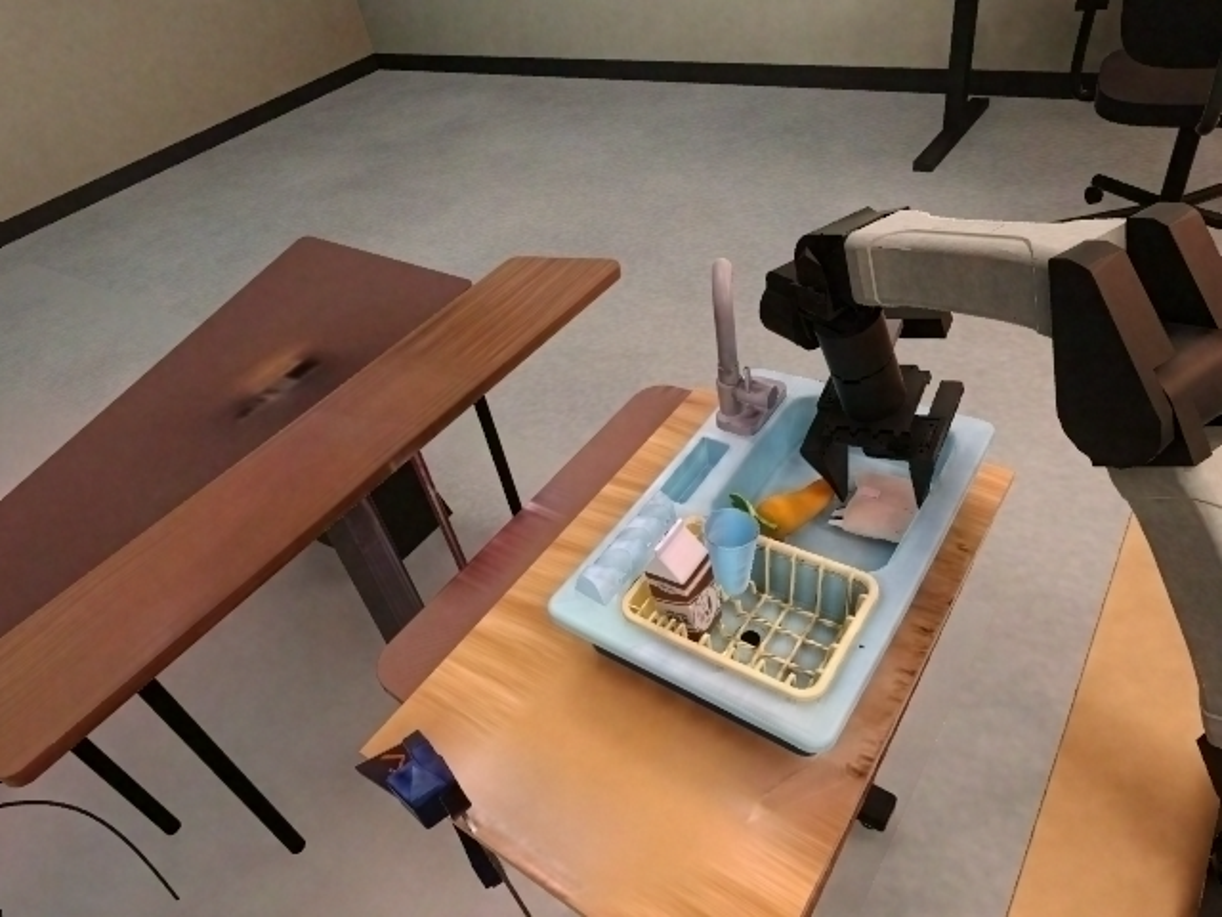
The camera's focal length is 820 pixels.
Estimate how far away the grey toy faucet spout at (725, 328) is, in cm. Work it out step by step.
True span ≈ 12.3 cm
Endpoints: (720, 258), (729, 383)
Span in the image = √((729 - 720)² + (383 - 258)²) = 125 px
Depth = focal length · true span / span in the image = 820 · 12.3 / 125 = 80.7 cm
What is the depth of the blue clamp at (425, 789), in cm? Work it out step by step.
True span ≈ 4.3 cm
Endpoints: (405, 807), (450, 769)
Span in the image = √((450 - 405)² + (807 - 769)²) = 59 px
Depth = focal length · true span / span in the image = 820 · 4.3 / 59 = 59.8 cm
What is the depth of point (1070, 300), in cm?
44.2
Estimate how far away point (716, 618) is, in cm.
69.5
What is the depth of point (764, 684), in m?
0.617
